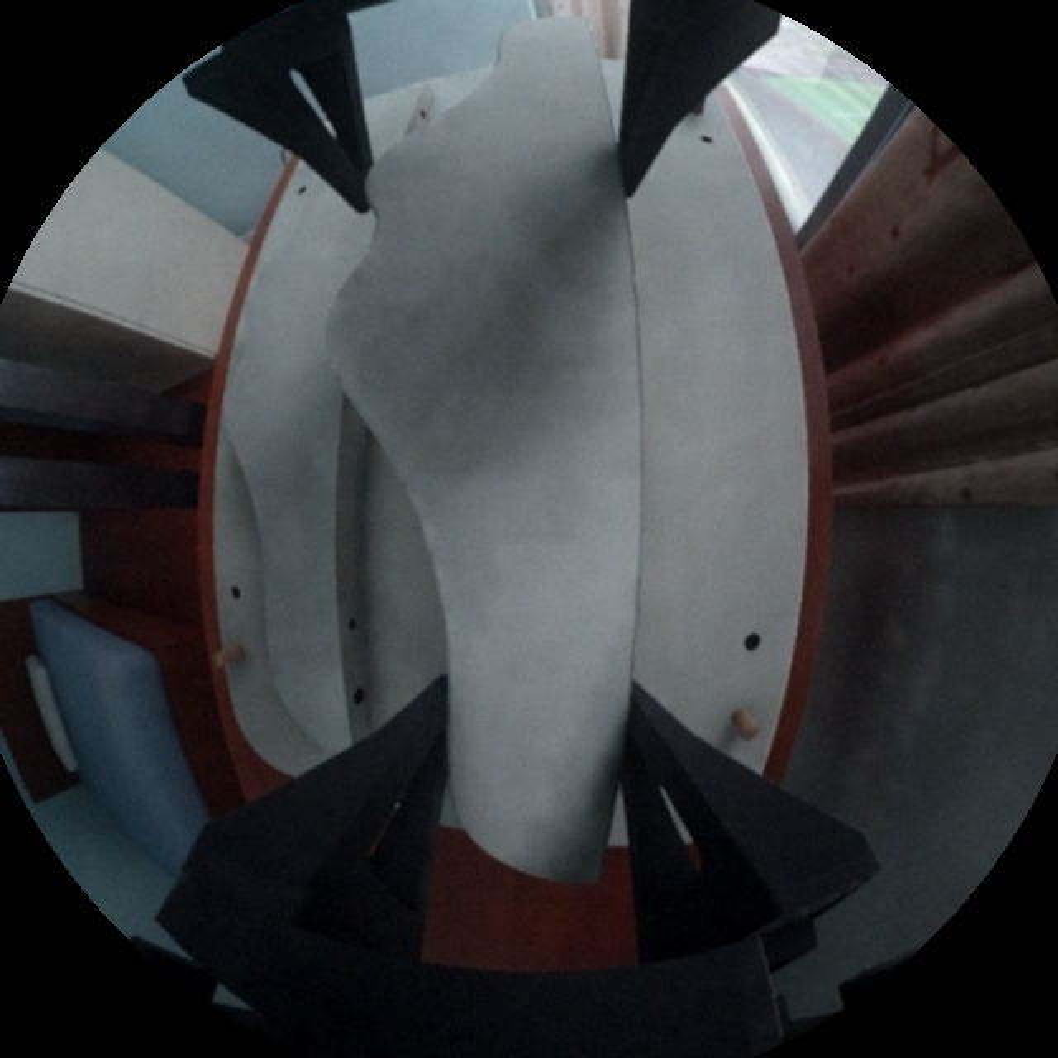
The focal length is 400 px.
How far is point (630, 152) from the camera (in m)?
0.072
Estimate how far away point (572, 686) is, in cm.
8.7
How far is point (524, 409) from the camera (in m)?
0.085
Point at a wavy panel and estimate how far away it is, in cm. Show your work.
Location: (534, 473)
Endpoints: (392, 462), (644, 445)
Apparent size = sqrt((644 - 392)^2 + (462 - 445)^2) = 253 px
Real size ≈ 5.7 cm
Depth = focal length * real size / apparent size = 400 * 5.7 / 253 = 9.0 cm
